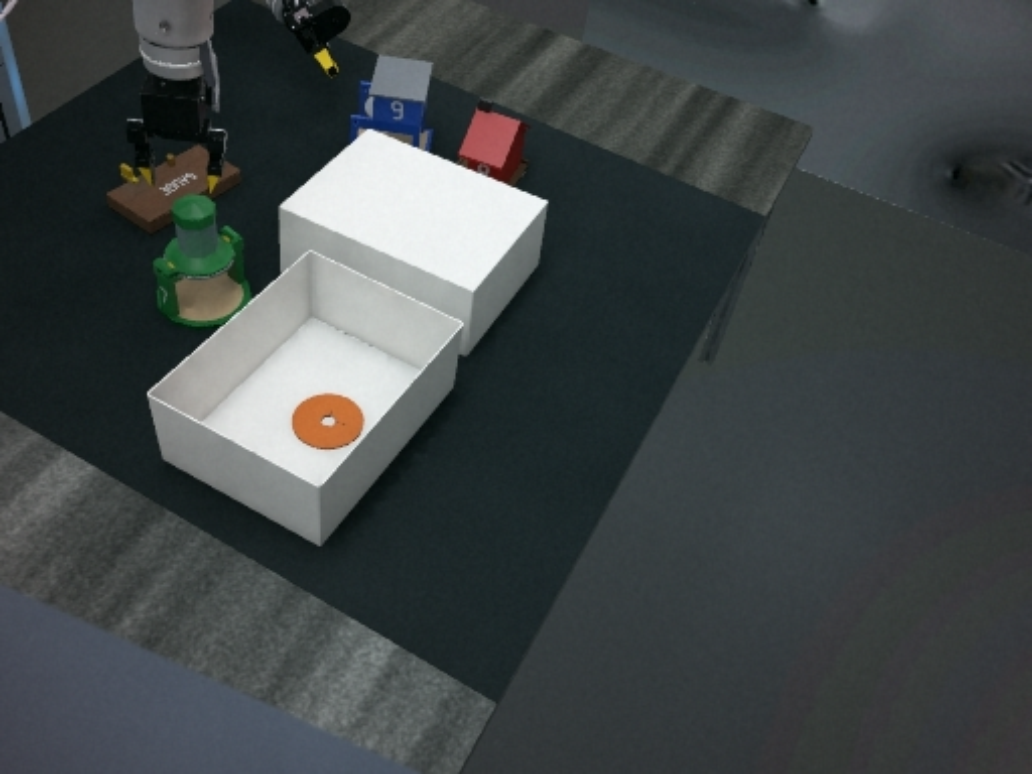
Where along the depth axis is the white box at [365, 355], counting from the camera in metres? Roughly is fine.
Approx. 1.7 m.
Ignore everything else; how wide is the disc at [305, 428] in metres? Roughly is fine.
Approx. 0.1 m.
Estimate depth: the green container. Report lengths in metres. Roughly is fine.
Approx. 1.6 m.
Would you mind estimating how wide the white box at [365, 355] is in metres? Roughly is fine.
Approx. 0.4 m.
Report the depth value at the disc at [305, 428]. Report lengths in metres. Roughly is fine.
Approx. 1.6 m.
